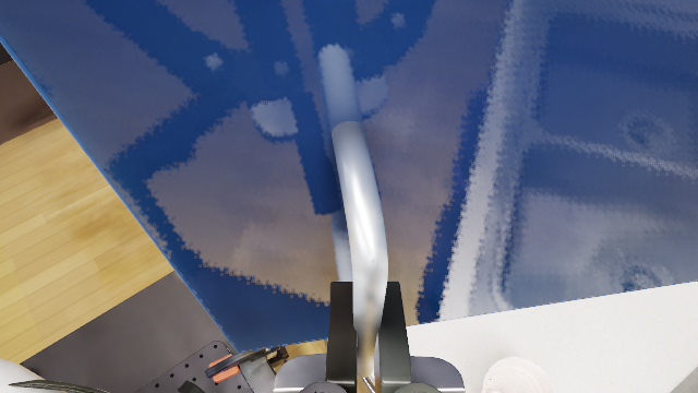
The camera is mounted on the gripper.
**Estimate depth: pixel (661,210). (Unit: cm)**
16.8

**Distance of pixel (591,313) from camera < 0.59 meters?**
No.

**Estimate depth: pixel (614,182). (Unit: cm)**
14.6

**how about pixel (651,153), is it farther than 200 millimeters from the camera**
No.

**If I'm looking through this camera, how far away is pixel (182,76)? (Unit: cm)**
8.7

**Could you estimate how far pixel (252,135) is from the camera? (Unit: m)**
0.103

